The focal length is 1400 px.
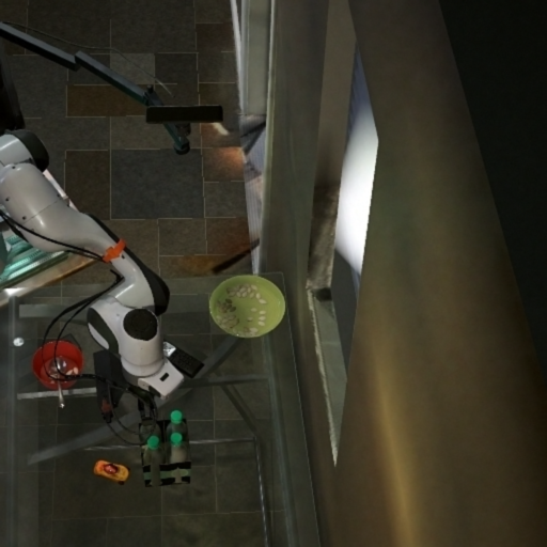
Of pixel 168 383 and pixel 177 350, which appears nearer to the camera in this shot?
pixel 168 383

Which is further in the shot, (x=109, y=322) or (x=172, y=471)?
(x=172, y=471)

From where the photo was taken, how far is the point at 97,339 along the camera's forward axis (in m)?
2.853

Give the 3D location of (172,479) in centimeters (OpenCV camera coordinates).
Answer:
(-22.6, 46.0, 312.3)

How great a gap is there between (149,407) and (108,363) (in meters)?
0.138

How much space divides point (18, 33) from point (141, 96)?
15.70 inches

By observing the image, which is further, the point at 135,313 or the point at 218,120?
the point at 218,120

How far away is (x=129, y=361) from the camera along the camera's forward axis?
281.9cm

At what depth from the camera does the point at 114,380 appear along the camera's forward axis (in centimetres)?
289.4

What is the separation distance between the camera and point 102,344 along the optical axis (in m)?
2.850

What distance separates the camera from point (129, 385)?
114.36 inches

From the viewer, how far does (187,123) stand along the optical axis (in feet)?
10.415

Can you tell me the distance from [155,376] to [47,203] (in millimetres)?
415

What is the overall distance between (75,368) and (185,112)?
66.9 centimetres

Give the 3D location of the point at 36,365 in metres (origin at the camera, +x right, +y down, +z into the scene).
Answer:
(-0.558, 0.218, 3.293)

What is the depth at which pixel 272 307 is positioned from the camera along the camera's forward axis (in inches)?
135.71

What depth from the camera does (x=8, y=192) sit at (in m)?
2.802
